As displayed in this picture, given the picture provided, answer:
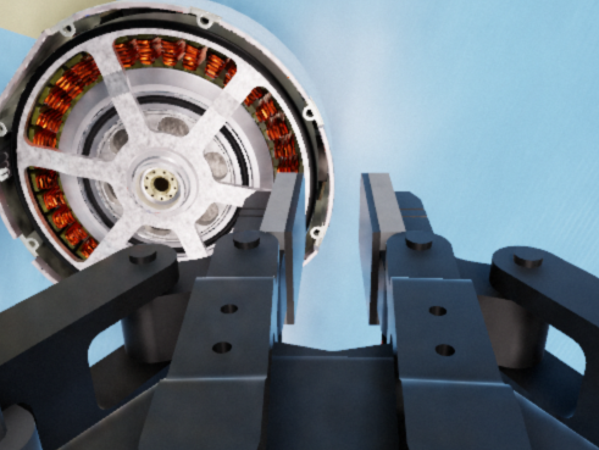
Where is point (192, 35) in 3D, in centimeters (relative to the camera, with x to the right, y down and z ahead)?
(-2.7, -4.8, 15.9)

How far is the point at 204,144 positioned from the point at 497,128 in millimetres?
93

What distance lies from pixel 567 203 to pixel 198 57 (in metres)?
0.13

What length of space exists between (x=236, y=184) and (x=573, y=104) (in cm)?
10.8

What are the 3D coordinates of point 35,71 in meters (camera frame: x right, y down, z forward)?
(-0.069, -0.040, 0.165)

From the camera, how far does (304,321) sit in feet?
0.76

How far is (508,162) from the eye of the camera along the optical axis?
0.20m

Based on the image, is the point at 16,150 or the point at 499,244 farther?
the point at 499,244

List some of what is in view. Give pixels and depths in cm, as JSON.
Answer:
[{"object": "spoked rotor", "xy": [181, 177], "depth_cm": 16.9}]

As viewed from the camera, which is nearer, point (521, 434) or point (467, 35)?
point (521, 434)

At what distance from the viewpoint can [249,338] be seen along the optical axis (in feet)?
0.27

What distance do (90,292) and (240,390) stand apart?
4.4 centimetres

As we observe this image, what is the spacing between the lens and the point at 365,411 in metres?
0.08

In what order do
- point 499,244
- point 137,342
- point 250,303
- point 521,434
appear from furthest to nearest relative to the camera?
point 499,244
point 137,342
point 250,303
point 521,434

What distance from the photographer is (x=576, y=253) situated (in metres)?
0.21

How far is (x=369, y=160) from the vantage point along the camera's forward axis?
0.20 meters

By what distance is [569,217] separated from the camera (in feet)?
0.69

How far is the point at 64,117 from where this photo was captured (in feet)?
0.57
